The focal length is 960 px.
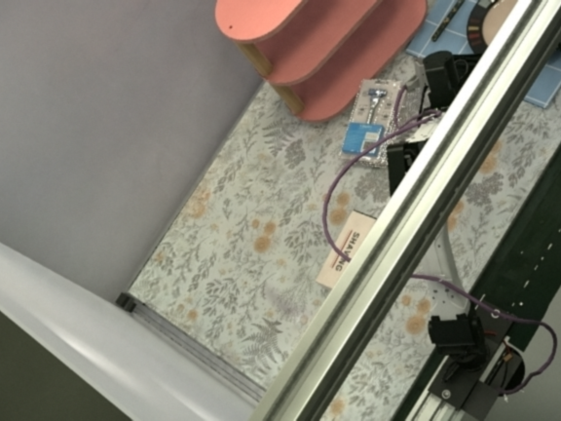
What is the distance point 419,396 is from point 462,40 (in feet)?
2.52

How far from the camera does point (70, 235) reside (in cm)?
202.1

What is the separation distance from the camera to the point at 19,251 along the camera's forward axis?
6.339 feet

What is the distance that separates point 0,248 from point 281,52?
2.320 feet

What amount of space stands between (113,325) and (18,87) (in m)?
0.48

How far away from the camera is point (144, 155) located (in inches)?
82.34

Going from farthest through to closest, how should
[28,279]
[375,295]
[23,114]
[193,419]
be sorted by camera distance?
[23,114] > [28,279] > [193,419] > [375,295]

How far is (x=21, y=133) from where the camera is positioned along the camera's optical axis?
181.5 cm

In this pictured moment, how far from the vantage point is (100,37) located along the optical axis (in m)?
1.86

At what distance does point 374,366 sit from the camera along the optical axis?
1866 millimetres

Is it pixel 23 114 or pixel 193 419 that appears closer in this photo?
pixel 193 419

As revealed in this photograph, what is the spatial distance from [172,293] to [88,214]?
264 mm

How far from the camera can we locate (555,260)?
5.907 ft

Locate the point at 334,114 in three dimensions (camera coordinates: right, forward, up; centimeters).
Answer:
(11.9, 211.4, 21.1)

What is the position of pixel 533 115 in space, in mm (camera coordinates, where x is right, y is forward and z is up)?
(506, 1935, 190)

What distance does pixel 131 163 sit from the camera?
2.07 metres

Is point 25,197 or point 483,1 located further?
point 483,1

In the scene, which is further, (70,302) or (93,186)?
(93,186)

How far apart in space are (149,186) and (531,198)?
0.83m

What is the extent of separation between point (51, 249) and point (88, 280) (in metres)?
0.15

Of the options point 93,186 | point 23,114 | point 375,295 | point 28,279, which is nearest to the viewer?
point 375,295

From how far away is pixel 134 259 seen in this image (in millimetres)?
2207

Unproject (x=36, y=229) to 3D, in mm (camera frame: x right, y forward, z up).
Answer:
(-497, 1941, -39)
